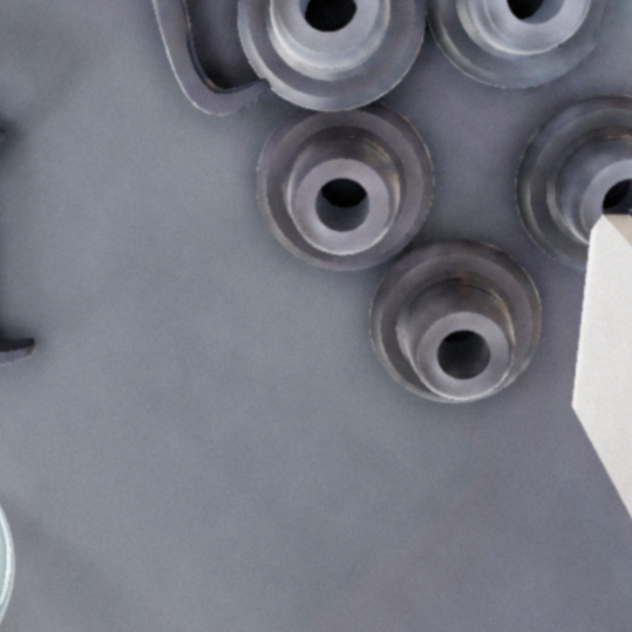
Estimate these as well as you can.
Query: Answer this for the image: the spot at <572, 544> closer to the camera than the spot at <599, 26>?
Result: no
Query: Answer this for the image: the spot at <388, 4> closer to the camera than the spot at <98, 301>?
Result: yes
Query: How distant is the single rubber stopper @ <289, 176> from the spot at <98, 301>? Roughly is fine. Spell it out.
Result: five centimetres
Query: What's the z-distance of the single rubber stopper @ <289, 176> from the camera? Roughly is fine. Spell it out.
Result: nineteen centimetres
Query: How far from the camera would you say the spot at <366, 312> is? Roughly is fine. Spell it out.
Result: twenty centimetres
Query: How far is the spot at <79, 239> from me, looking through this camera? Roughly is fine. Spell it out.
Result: twenty centimetres
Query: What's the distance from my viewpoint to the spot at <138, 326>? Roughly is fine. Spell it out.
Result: twenty centimetres
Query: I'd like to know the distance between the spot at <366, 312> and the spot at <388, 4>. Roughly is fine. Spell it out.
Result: six centimetres
